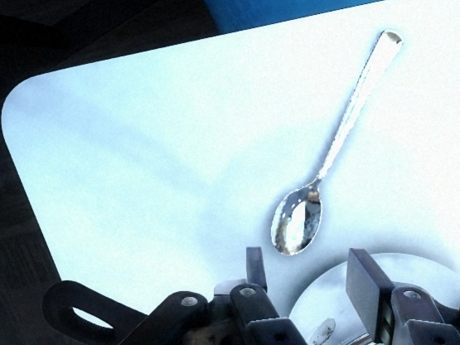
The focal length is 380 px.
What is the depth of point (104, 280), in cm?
31.6
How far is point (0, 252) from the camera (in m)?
1.002
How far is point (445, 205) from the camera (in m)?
0.289
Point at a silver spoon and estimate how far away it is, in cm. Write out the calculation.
Pixel: (302, 227)
Edges: (281, 253), (383, 30)
Size in pixels = sqrt((383 - 281)^2 + (253 - 30)^2) = 245 px
Real size ≈ 17.1 cm
Distance = focal length * real size / size in pixels = 380 * 17.1 / 245 = 26.5 cm
